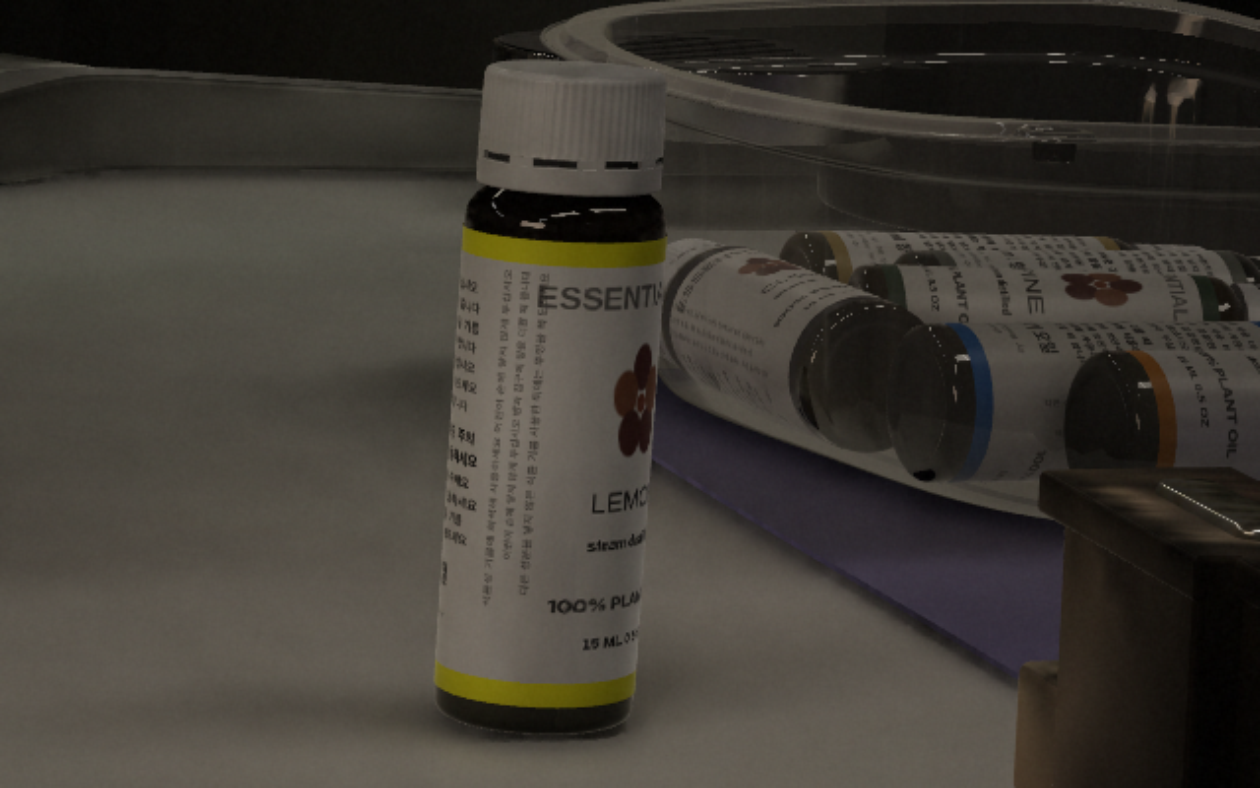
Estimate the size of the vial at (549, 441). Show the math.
Real size ≈ 7.9 cm
Opposite edges: (529, 734), (577, 61)
Apparent size = √((577 - 529)² + (734 - 61)²) = 675 px
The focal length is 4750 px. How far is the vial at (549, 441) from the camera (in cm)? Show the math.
Depth = focal length × real size / apparent size = 4750 × 7.9 / 675 = 55.6 cm
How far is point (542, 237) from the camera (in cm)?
54.6
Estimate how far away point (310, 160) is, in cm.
110.3
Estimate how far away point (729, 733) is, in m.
0.565
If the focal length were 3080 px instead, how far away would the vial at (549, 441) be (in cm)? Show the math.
Depth = focal length × real size / apparent size = 3080 × 7.9 / 675 = 36.0 cm
